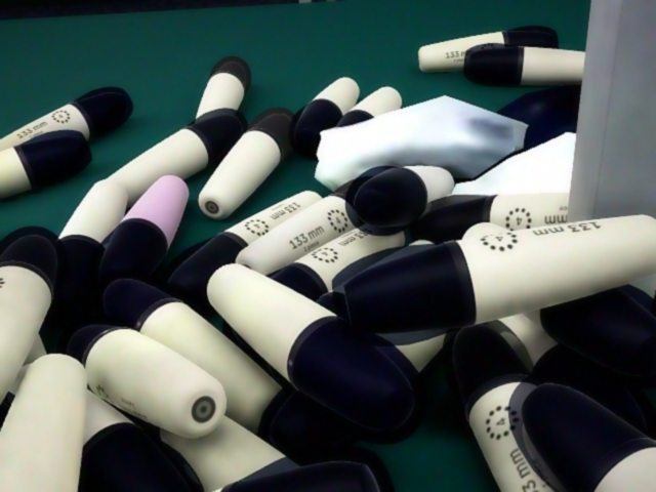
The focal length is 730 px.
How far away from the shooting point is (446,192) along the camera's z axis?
0.501 m

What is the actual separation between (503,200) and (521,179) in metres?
0.104

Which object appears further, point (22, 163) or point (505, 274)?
point (22, 163)

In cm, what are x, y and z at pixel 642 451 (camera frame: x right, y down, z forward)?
(10.6, 7.0, 24.8)

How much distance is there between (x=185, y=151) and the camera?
0.583 m

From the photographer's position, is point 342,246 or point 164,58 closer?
point 342,246

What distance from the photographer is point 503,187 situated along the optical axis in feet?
1.683

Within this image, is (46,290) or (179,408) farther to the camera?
(46,290)

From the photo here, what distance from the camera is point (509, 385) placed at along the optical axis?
322mm

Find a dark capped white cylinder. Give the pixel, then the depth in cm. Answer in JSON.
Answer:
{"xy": [388, 95], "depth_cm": 65.0}

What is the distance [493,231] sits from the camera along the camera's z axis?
391 millimetres

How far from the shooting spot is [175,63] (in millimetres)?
870

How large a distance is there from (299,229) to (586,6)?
675 millimetres

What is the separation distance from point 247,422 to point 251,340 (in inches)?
1.55

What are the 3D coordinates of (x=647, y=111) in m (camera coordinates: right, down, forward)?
(0.135, -0.057, 0.310)

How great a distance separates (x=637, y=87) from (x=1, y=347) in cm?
30.2

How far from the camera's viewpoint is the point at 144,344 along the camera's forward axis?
0.338 meters

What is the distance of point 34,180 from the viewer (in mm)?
594
